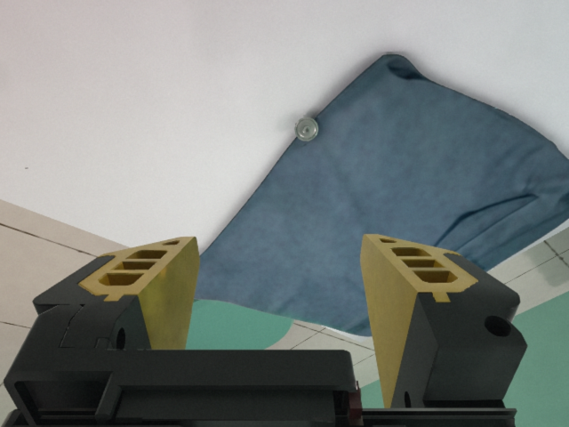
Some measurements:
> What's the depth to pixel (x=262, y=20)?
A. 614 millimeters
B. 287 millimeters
B
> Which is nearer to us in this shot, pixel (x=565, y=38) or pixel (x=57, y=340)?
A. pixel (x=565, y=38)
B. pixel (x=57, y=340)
B
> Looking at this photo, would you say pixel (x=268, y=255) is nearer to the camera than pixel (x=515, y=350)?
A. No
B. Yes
A
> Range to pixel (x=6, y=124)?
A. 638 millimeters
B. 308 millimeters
B
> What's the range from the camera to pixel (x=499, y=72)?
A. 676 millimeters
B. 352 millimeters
B
